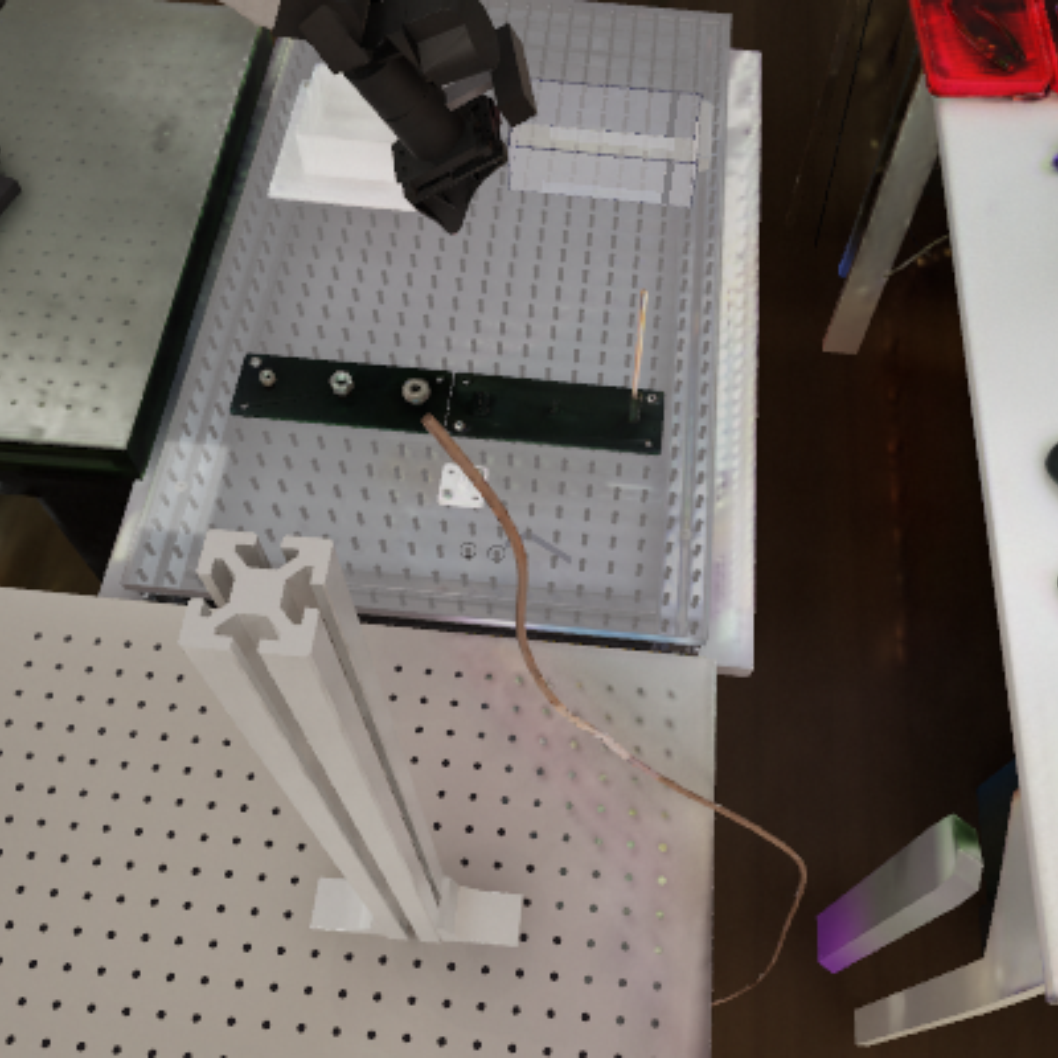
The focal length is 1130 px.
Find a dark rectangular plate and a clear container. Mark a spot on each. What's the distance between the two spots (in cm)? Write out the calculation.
Dark rectangular plate: at (477, 403), depth ≈ 104.6 cm
Clear container: at (633, 165), depth ≈ 113.8 cm
Offset across the image ≈ 29.1 cm
Depth offset = 113.8 - 104.6 = 9.2 cm
Straight-line distance = √(offset across the image² + depth offset²) = √(29.1² + 9.2²) = 30.5 cm
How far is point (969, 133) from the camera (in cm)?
133.1
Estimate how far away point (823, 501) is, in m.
1.908
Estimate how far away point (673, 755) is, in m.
0.904
